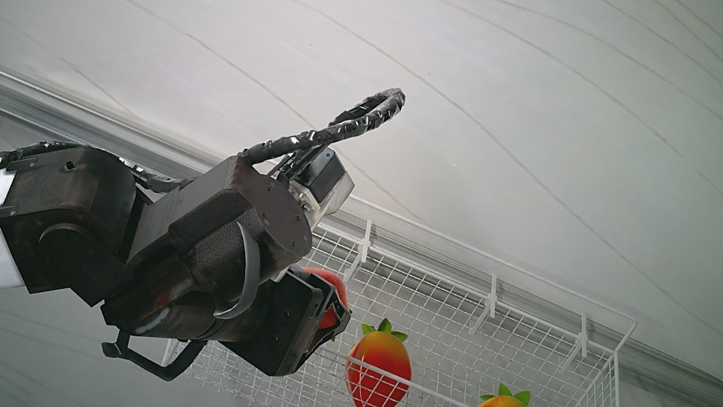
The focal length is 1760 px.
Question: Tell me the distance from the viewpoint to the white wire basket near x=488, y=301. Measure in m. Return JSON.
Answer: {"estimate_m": 1.44}

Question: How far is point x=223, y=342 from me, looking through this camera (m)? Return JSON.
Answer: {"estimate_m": 1.16}

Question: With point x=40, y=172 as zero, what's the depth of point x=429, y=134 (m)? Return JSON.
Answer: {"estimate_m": 0.34}

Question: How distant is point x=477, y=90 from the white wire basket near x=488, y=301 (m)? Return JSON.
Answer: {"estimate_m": 0.18}

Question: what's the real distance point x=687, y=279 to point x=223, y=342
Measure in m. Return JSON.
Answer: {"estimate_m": 0.47}

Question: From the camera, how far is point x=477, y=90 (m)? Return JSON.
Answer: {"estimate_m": 1.38}

